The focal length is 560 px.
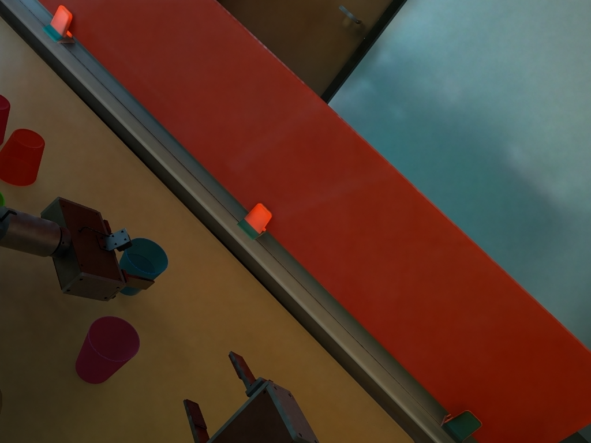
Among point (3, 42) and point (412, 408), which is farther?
point (3, 42)

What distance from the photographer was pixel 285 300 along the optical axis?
1.23m

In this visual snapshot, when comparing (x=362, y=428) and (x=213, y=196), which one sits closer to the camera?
(x=362, y=428)

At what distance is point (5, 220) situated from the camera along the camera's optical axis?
725mm

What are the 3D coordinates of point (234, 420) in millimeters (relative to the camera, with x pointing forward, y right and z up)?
(626, -69, -225)

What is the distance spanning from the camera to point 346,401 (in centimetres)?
111.7

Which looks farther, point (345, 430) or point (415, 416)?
point (415, 416)

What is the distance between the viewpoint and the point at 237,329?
3.536 ft

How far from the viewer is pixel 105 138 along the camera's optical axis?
4.101ft

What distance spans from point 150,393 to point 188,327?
162mm

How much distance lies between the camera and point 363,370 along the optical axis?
1192mm

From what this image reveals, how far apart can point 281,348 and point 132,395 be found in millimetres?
348

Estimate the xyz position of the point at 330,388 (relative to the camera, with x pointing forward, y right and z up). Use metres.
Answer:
(1.117, 0.071, -0.336)

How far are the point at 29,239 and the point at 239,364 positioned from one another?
1.089ft

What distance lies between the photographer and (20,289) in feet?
2.82

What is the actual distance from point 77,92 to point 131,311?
0.64 meters

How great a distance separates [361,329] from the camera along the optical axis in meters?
1.24

